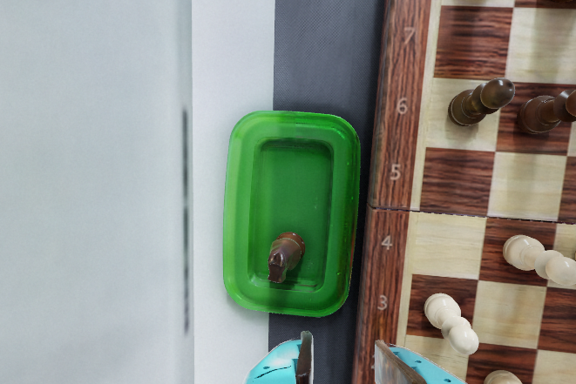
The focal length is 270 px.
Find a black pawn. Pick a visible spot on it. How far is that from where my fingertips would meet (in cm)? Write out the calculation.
Where the fingertips would meet: pixel (327, 347), depth ≈ 9.3 cm
Black pawn: pixel (494, 94), depth ≈ 9.1 cm
Ahead = object depth − fingertip depth = 9.1 − 9.3 = -0.2 cm
Right of the fingertips ≈ 5.7 cm
Down from the fingertips ≈ -8.7 cm
Straight-line distance = √(ahead² + right² + down²) = √((-0.2)² + 5.7² + (-8.7)²) = 10.4 cm
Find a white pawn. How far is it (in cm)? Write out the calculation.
Position in the image: (439, 306)
Opposite edges: (429, 297), (476, 350)
Apparent size = √((476 − 429)² + (350 − 297)²) = 71 px
True size ≈ 2.9 cm
Distance = focal length × true size ÷ apparent size = 270 × 2.9 ÷ 71 = 11.0 cm
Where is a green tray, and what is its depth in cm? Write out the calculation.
Position in the image: (312, 190)
Opposite edges: (282, 314), (298, 111)
Apparent size = √((298 − 282)² + (314 − 111)²) = 204 px
True size ≈ 11.4 cm
Distance = focal length × true size ÷ apparent size = 270 × 11.4 ÷ 204 = 15.1 cm
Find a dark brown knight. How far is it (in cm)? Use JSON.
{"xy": [292, 246], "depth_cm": 13.3}
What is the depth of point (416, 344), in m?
0.13
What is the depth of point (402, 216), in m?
0.12
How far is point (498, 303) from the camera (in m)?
0.12
